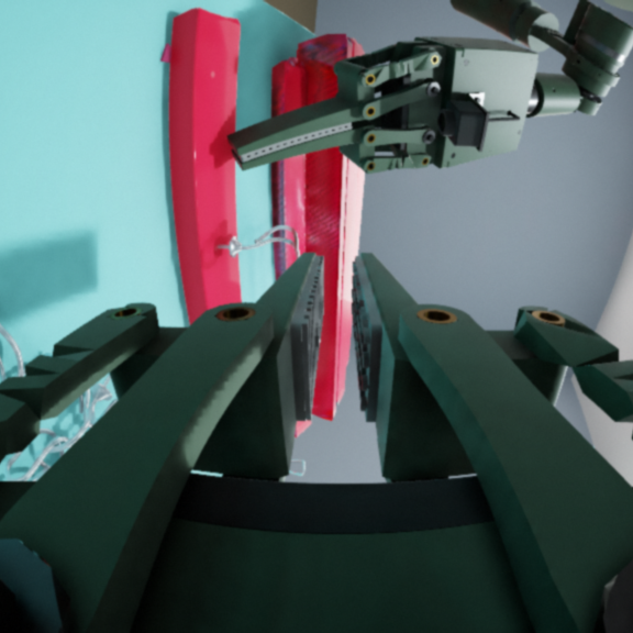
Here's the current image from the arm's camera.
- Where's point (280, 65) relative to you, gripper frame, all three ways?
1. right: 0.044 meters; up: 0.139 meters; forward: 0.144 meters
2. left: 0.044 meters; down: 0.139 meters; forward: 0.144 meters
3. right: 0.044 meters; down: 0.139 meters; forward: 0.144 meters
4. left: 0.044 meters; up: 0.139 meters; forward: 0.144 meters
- 4. left: 0.044 meters; up: 0.139 meters; forward: 0.144 meters
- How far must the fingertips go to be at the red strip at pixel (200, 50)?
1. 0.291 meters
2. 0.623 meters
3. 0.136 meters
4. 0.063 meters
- 3. 0.136 meters
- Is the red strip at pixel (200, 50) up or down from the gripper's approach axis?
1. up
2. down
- 1. up
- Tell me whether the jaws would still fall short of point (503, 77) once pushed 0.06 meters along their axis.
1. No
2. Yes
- 2. Yes
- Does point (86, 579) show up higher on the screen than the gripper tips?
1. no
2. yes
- 1. no
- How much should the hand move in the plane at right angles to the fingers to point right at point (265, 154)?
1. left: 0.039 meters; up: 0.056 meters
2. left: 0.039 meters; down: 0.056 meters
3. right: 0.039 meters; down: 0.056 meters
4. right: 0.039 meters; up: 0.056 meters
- 1. left: 0.039 meters; up: 0.056 meters
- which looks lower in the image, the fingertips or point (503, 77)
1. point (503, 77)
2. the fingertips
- 2. the fingertips
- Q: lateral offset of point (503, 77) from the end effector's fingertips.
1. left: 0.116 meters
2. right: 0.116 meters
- 2. right: 0.116 meters
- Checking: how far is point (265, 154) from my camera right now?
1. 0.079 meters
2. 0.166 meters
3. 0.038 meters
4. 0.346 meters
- 2. 0.166 meters
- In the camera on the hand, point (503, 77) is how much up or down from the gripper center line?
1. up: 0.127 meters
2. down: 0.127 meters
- 1. up: 0.127 meters
